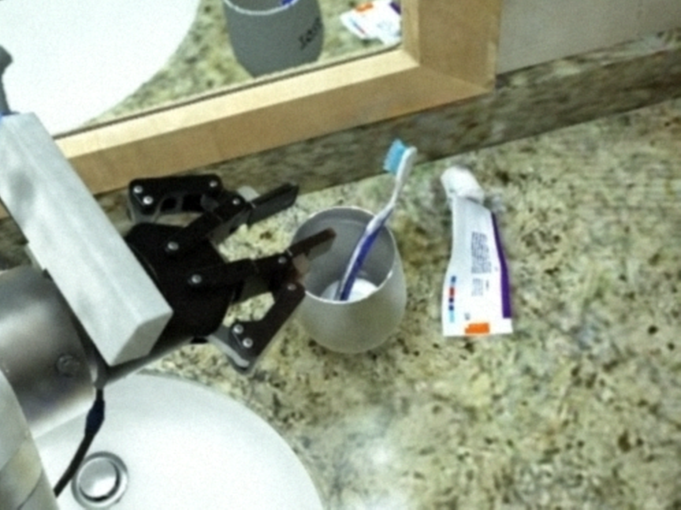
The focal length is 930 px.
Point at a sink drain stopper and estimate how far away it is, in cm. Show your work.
Location: (97, 486)
Edges: (97, 459), (97, 497)
Size in pixels = 497 - 459 = 38 px
Physical size: about 3.6 cm
Depth = focal length * physical size / size in pixels = 930 * 3.6 / 38 = 88.1 cm
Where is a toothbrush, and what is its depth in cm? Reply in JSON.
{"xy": [404, 163], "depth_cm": 61.0}
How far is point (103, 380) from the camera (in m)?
0.51
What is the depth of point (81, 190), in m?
0.45
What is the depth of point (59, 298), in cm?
49.1
